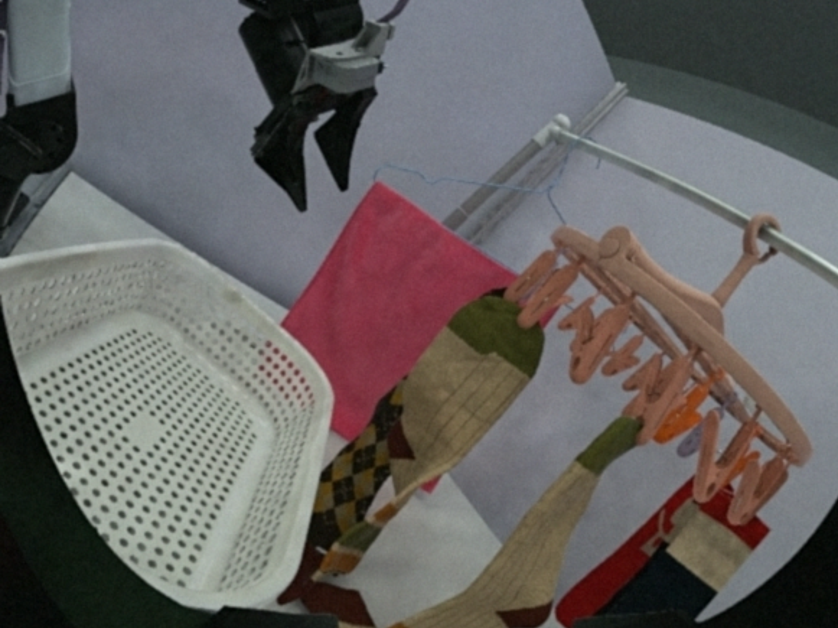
Operator: What advance is still needed to bring the fingertips level with the clothes rack @ 734,215? Reply in plain English.
Robot: 0.299 metres from the fingertips.
Operator: What advance is still needed to bring the fingertips level with the beige ribbed sock @ 530,578? Reply in plain English.
Robot: 0.146 metres from the fingertips.
Operator: What advance is still needed to bring the fingertips level with the pink clip hanger @ 616,282? Reply in plain English.
Robot: 0.291 metres from the fingertips.
Operator: What advance is still needed to bring the fingertips level with the white perforated basket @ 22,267? Reply in plain English.
Robot: 0.077 metres from the fingertips.
Operator: What advance is still needed to bring the fingertips level with the spot at pixel 296,201? Reply in plain English.
Robot: 0.336 metres from the fingertips.
Operator: What advance is still needed to bring the fingertips level with the spot at pixel 760,225? Reply in plain English.
Robot: 0.276 metres from the fingertips.
